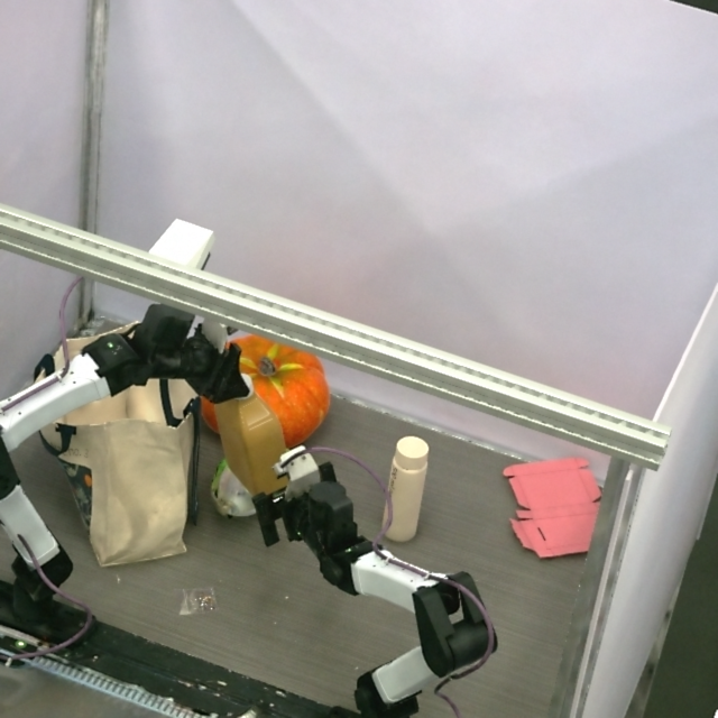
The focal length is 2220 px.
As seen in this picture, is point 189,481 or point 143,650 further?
point 189,481

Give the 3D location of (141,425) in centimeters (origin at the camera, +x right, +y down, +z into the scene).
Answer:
(-35.4, 10.9, 362.8)

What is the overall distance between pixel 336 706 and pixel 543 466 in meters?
0.72

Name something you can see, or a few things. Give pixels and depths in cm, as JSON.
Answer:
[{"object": "pink unfolded box", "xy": [570, 503], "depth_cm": 394.9}, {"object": "small clear plastic packet", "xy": [206, 597], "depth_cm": 366.6}, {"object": "cream bottle", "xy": [406, 509], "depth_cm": 377.8}]

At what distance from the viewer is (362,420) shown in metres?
4.07

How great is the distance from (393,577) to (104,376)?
522 mm

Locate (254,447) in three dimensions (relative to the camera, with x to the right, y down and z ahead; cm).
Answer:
(-16.7, 14.0, 354.4)

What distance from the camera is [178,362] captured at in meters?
3.39

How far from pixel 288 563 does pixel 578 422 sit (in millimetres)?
1256

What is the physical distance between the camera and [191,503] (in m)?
3.85

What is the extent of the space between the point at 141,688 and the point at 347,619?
0.37m

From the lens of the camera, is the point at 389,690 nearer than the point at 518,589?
Yes

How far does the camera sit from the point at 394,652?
363.0 centimetres

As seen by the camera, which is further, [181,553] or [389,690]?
[181,553]

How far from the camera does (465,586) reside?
316.4 cm

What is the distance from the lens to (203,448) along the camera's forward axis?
3.96 m

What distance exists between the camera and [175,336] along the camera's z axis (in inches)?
131.68

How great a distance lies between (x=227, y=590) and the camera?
369.6 centimetres
